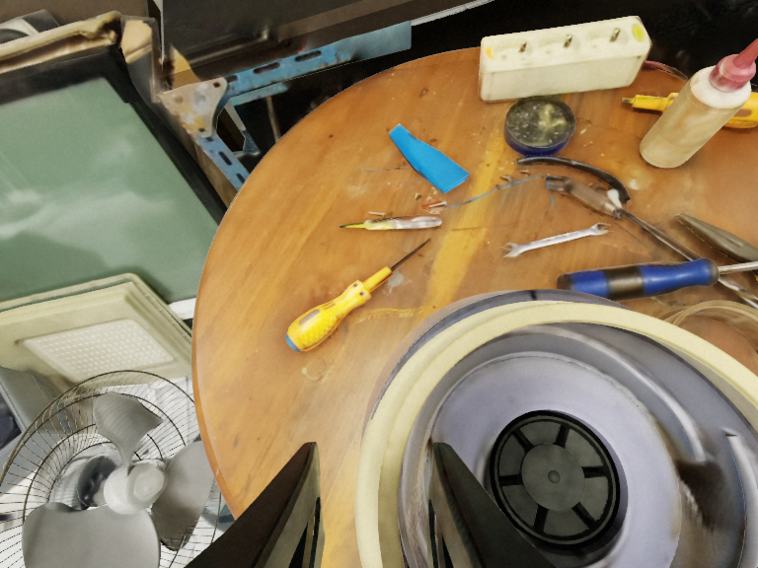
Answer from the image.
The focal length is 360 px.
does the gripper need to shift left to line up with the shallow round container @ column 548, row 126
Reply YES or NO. NO
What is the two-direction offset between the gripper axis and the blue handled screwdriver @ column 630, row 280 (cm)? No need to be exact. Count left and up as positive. [-20, -2]
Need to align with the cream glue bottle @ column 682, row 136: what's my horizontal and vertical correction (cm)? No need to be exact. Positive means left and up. [-26, 9]
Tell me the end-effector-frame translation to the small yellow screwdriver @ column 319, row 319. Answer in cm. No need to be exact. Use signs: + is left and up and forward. [5, -6, 21]
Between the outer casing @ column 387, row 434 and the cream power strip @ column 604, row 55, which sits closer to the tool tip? outer casing
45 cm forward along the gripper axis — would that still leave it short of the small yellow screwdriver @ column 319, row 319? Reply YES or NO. NO
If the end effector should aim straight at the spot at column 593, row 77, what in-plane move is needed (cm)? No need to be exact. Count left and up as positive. [-22, 15]
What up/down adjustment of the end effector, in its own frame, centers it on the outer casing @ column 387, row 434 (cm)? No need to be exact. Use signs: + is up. -2
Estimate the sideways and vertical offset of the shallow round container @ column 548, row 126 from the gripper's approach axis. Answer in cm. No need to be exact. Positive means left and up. [-17, 10]
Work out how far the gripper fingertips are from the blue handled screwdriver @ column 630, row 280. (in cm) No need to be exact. 28
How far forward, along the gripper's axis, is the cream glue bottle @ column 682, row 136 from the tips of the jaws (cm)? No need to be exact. 26
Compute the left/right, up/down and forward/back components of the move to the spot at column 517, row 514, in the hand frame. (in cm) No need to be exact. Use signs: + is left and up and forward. [-5, -4, 2]
